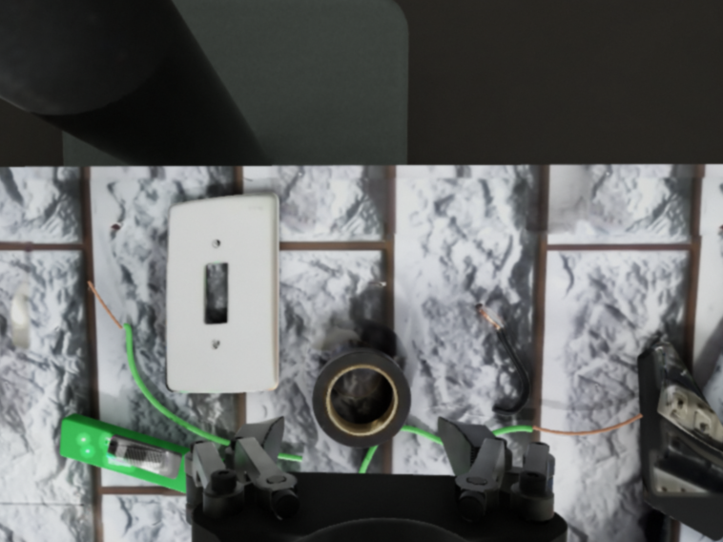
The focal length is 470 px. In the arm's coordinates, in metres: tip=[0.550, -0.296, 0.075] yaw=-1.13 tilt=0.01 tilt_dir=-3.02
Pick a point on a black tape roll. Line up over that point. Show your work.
Black tape roll: pixel (348, 429)
Where the gripper would land: (357, 392)
Error right in the picture ≈ -0.005 m
Error up in the picture ≈ -0.018 m
Picture right, in the arm's axes = (cos(yaw), sin(yaw)) = (cos(-1.13), sin(-1.13)) = (0.427, -0.904)
Picture up, in the arm's axes = (-sin(yaw), cos(yaw)) = (0.904, 0.427)
Move = error right × picture right + error up × picture up = -0.005 × (0.427, -0.904) + (-0.018) × (0.904, 0.427) = (-0.018, -0.003) m
Goal = tip + move = (0.550, -0.296) + (-0.018, -0.003) = (0.532, -0.299) m
Distance to move = √((-0.018)² + (-0.003)²) = 0.018 m
Lined up to begin with (within 0.02 m)? 0.018 < 0.02, so yes
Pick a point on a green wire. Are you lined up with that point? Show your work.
Green wire: pixel (133, 367)
Where the gripper would land: (357, 392)
Error right in the picture ≈ -0.137 m
Error up in the picture ≈ 0.016 m
Picture right, in the arm's axes = (cos(yaw), sin(yaw)) = (cos(-1.13), sin(-1.13)) = (0.427, -0.904)
Picture up, in the arm's axes = (-sin(yaw), cos(yaw)) = (0.904, 0.427)
Move = error right × picture right + error up × picture up = -0.137 × (0.427, -0.904) + 0.016 × (0.904, 0.427) = (-0.044, 0.131) m
Goal = tip + move = (0.550, -0.296) + (-0.044, 0.131) = (0.506, -0.165) m
Distance to move = √((-0.044)² + 0.131²) = 0.138 m
Lined up (within 0.02 m)? 0.138 ≥ 0.02, so no
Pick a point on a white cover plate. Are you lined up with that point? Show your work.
White cover plate: pixel (195, 239)
Where the gripper would land: (357, 392)
Error right in the picture ≈ -0.097 m
Error up in the picture ≈ 0.094 m
Picture right, in the arm's axes = (cos(yaw), sin(yaw)) = (cos(-1.13), sin(-1.13)) = (0.427, -0.904)
Picture up, in the arm's axes = (-sin(yaw), cos(yaw)) = (0.904, 0.427)
Move = error right × picture right + error up × picture up = -0.097 × (0.427, -0.904) + 0.094 × (0.904, 0.427) = (0.044, 0.128) m
Goal = tip + move = (0.550, -0.296) + (0.044, 0.128) = (0.594, -0.168) m
Distance to move = √(0.044² + 0.128²) = 0.135 m
Lined up (within 0.02 m)? 0.135 ≥ 0.02, so no
